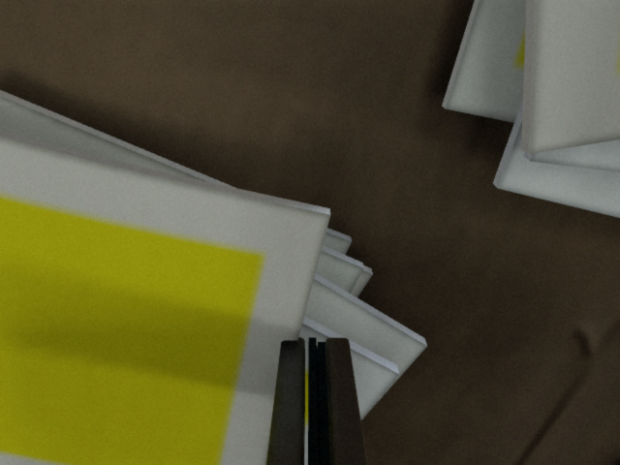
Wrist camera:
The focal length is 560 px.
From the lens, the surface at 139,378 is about 14.9 cm away.
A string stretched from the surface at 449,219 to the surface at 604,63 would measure 8.3 cm.
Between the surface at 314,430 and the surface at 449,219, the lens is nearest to the surface at 314,430.
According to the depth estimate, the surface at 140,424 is 15.5 cm from the camera.
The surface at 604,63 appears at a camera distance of 10.4 cm.
